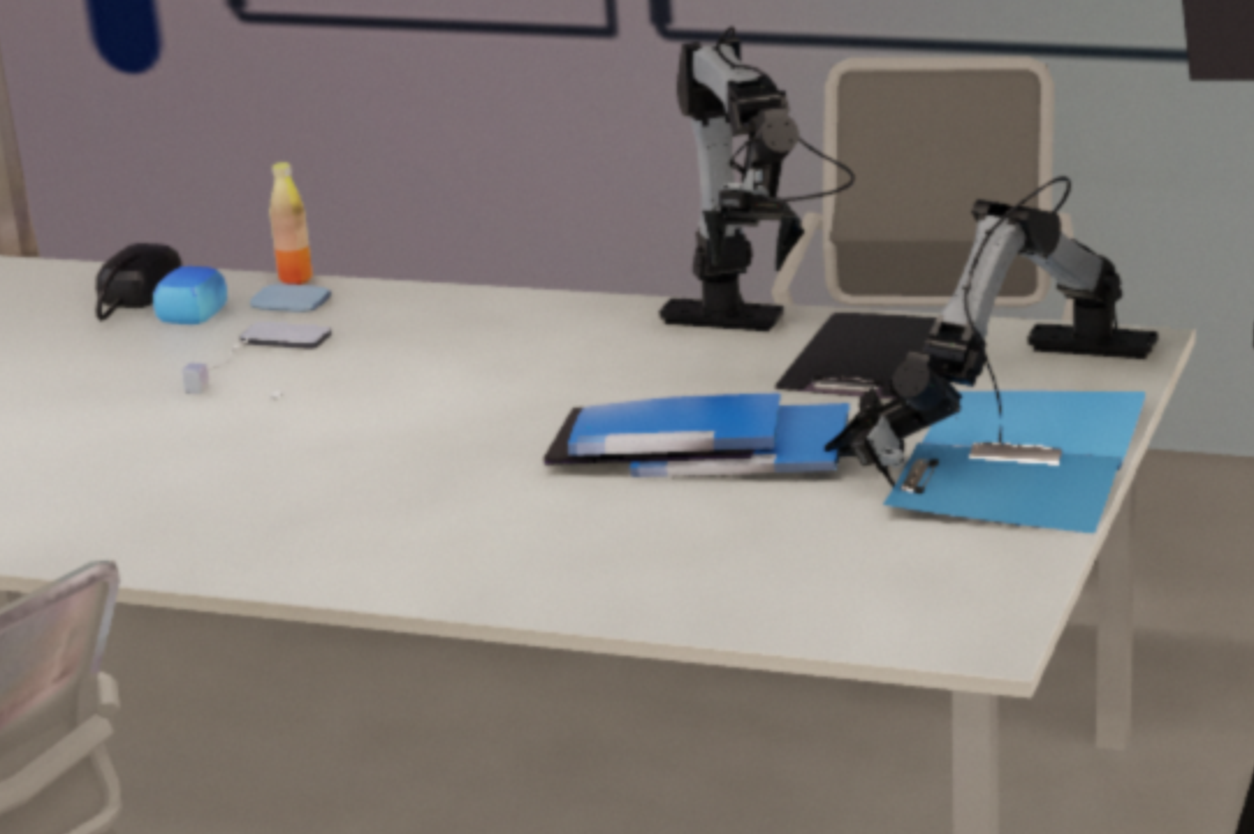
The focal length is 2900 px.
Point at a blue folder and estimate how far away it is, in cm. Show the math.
Location: (719, 425)
Endpoints: (572, 427), (778, 420)
Apparent span = sqrt((778 - 572)^2 + (427 - 420)^2) = 206 px
Real span: about 30.8 cm
Distance from the camera = focal length * real span / apparent span = 2900 * 30.8 / 206 = 433.6 cm
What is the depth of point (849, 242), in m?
5.438
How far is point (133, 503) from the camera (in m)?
4.289
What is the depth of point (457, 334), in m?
4.801
